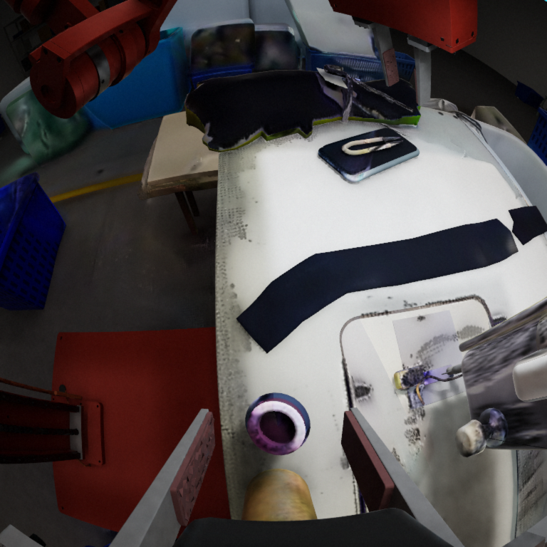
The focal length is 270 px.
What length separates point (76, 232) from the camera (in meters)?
1.16

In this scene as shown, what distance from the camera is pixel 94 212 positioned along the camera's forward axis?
3.992 feet

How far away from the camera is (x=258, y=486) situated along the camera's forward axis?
0.14 m

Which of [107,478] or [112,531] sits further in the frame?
[112,531]

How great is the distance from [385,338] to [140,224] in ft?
4.02

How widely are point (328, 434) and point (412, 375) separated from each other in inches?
3.23

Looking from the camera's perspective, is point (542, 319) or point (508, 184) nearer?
point (542, 319)

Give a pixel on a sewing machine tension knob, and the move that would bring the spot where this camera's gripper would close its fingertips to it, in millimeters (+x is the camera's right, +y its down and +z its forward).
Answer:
(497, 426), offset (109, 4, -24)

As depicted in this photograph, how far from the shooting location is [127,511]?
0.40 meters

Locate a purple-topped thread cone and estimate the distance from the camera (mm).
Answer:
(286, 428), 104 mm

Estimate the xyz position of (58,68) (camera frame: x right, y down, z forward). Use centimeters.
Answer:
(-14.9, -14.1, 10.3)

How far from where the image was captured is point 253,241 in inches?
10.48

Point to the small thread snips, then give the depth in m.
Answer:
(366, 150), 0.312 m

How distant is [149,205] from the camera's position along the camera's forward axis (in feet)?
3.98

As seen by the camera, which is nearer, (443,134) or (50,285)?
(443,134)

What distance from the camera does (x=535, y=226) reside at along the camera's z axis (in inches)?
10.91

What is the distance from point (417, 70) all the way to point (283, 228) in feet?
0.76

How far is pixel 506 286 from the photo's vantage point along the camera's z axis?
0.23 meters

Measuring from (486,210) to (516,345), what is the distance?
30.2 centimetres

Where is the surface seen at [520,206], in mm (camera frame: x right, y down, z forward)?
(408, -111, 301)
